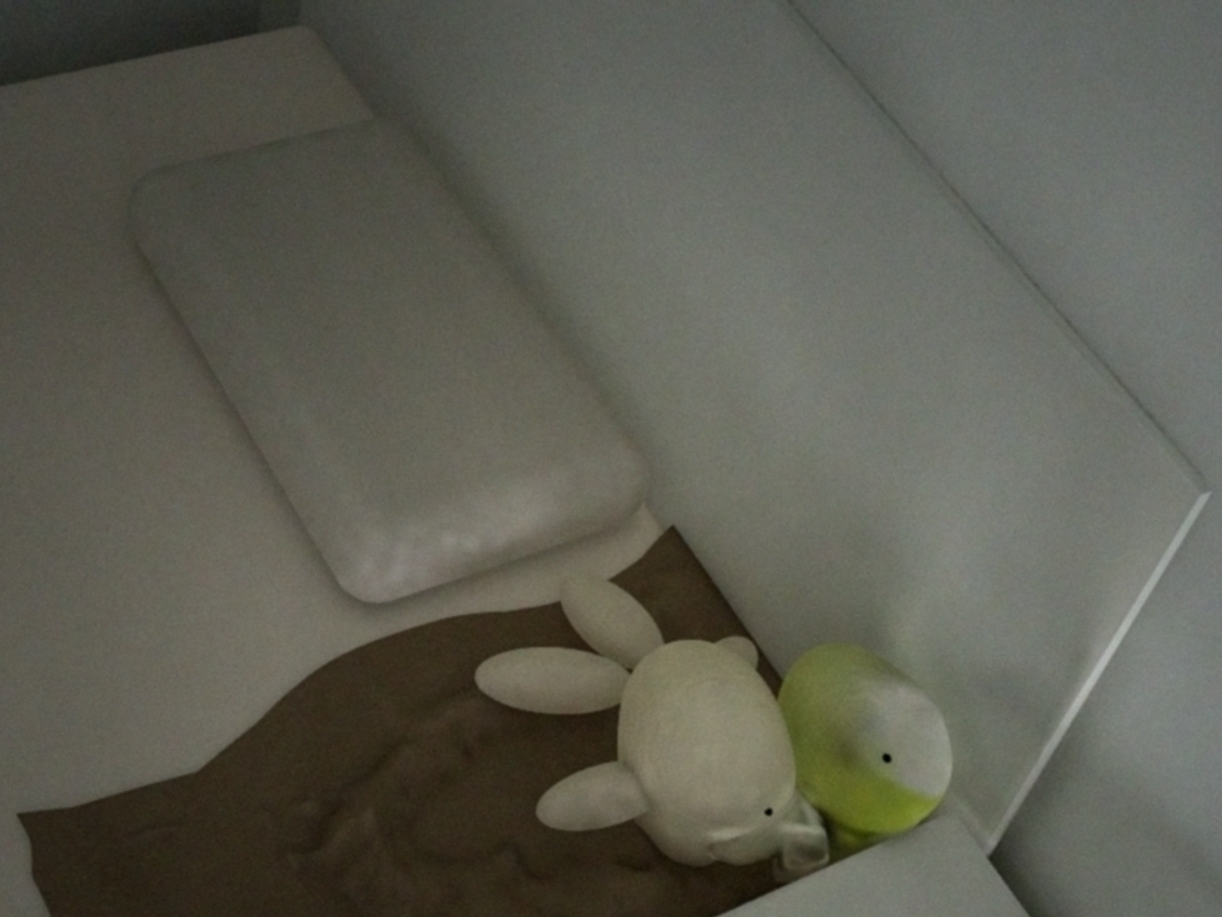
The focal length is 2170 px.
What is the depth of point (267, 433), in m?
2.346
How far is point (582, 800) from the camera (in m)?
2.086
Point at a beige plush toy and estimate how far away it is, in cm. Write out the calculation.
Pixel: (695, 726)
Edge pixels: (593, 829), (671, 642)
Size in the image = sqrt((671 - 593)^2 + (829 - 642)^2) = 203 px
Physical size ≈ 19.6 cm
Distance from the camera = focal length * physical size / size in the image = 2170 * 19.6 / 203 = 209.5 cm
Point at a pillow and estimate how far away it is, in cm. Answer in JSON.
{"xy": [305, 271], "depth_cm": 245.8}
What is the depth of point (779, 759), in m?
2.034
